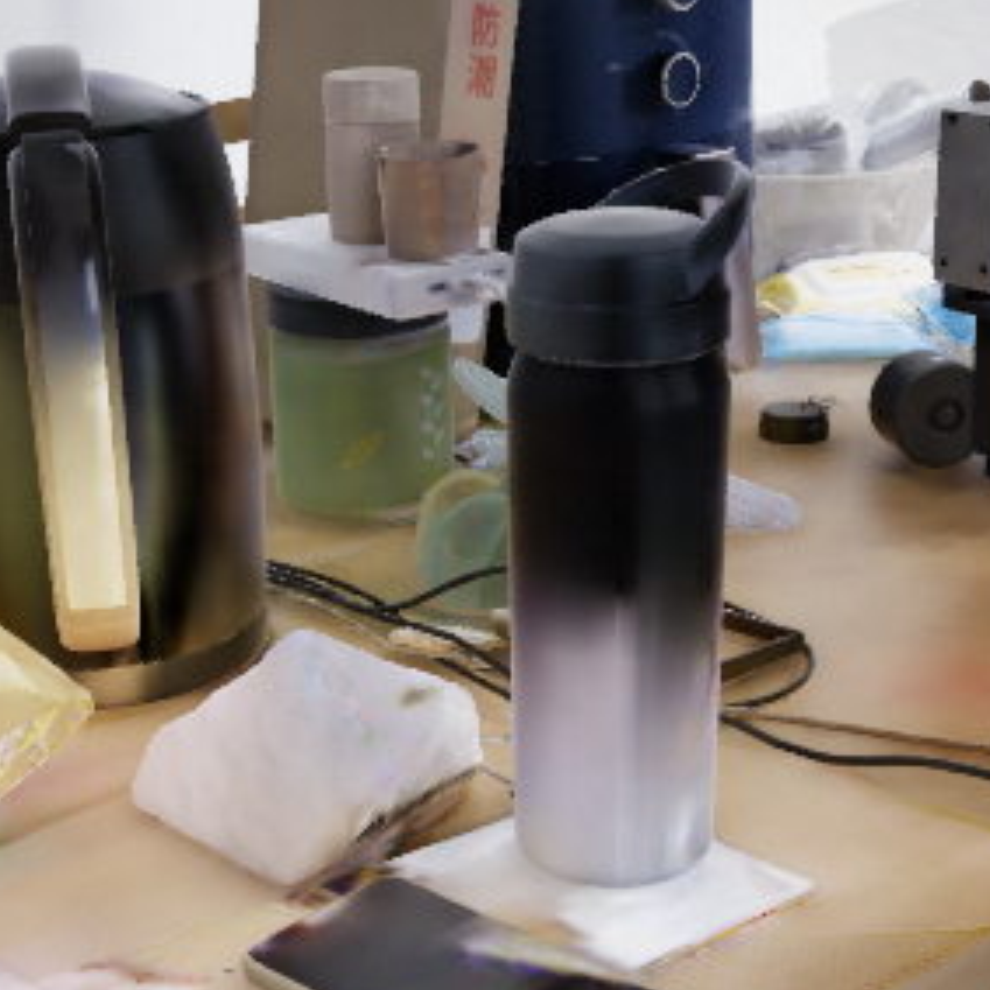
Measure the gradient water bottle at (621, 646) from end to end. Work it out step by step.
Real size: about 17.8 cm
Edge pixels: (617, 363), (626, 888)
Size in the image = sqrt((626 - 617)^2 + (888 - 363)^2) = 525 px
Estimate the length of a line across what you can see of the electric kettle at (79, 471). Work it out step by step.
Real size: about 26.0 cm
Edge pixels: (40, 46), (102, 709)
Size in the image = sqrt((102 - 40)^2 + (709 - 46)^2) = 666 px
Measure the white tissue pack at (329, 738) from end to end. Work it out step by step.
Real size: about 10.9 cm
Edge pixels: (179, 830), (433, 675)
Size in the image = sqrt((433 - 179)^2 + (830 - 675)^2) = 298 px
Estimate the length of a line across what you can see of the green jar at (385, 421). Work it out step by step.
Real size: about 9.3 cm
Edge pixels: (273, 428), (454, 417)
Size in the image = sqrt((454 - 273)^2 + (428 - 417)^2) = 181 px
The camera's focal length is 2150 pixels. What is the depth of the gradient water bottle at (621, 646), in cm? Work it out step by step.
Depth = focal length * real size / size in the image = 2150 * 17.8 / 525 = 72.9 cm
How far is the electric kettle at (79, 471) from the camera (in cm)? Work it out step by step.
Depth = focal length * real size / size in the image = 2150 * 26.0 / 666 = 83.9 cm
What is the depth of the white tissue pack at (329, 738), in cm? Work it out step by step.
Depth = focal length * real size / size in the image = 2150 * 10.9 / 298 = 78.6 cm
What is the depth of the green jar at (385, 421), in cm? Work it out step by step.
Depth = focal length * real size / size in the image = 2150 * 9.3 / 181 = 110.5 cm
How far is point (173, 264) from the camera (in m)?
0.83
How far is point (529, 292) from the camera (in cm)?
65.8
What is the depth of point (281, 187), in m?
1.21
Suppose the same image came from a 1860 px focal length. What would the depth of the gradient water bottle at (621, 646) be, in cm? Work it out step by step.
Depth = focal length * real size / size in the image = 1860 * 17.8 / 525 = 63.1 cm
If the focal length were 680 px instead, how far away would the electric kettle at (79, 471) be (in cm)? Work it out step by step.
Depth = focal length * real size / size in the image = 680 * 26.0 / 666 = 26.5 cm
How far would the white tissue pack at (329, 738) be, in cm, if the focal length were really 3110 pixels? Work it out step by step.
Depth = focal length * real size / size in the image = 3110 * 10.9 / 298 = 113.8 cm
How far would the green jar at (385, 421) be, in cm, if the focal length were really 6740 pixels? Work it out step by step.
Depth = focal length * real size / size in the image = 6740 * 9.3 / 181 = 346.3 cm
